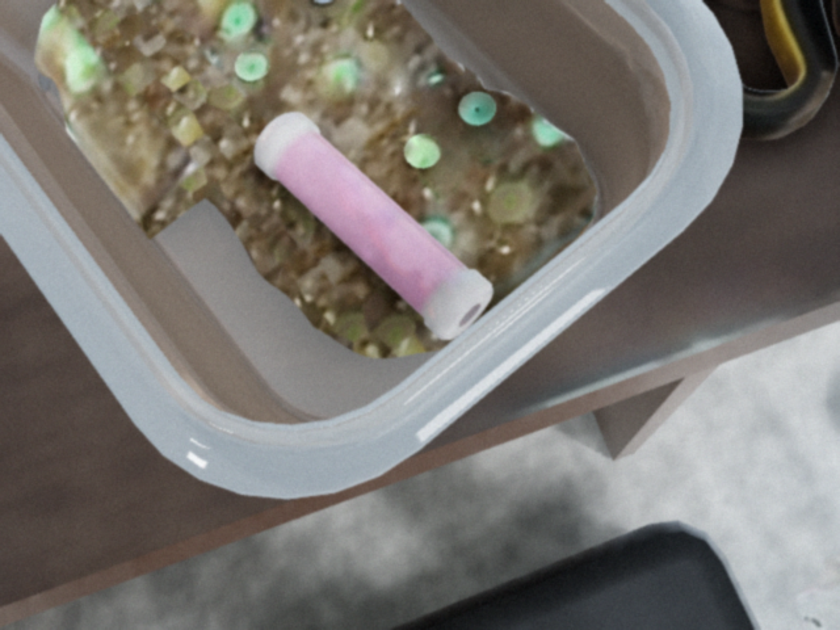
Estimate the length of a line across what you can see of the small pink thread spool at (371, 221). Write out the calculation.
True size ~ 1.2 cm
Edge pixels: (348, 246), (392, 200)
Size in pixels = sqrt((392 - 348)**2 + (246 - 200)**2) = 64 px
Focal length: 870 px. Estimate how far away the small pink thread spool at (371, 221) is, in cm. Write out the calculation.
Distance = focal length * true size / size in pixels = 870 * 1.2 / 64 = 16.3 cm
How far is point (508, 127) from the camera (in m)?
0.184
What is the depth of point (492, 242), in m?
0.176
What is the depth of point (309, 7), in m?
0.198
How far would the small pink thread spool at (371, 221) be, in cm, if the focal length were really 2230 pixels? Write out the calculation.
Distance = focal length * true size / size in pixels = 2230 * 1.2 / 64 = 41.8 cm
